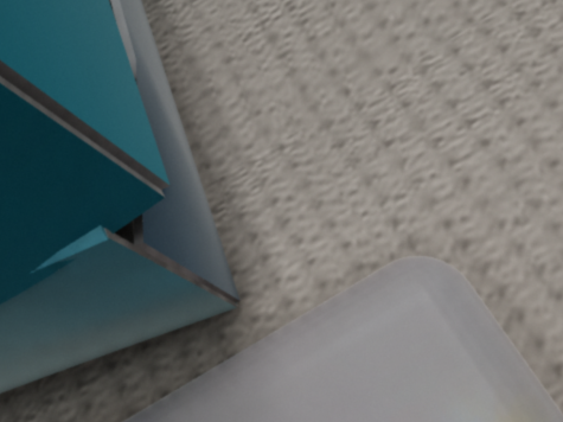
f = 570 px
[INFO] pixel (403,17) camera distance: 0.20 meters
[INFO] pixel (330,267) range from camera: 0.18 meters
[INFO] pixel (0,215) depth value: 0.07 meters
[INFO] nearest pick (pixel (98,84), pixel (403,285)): pixel (98,84)
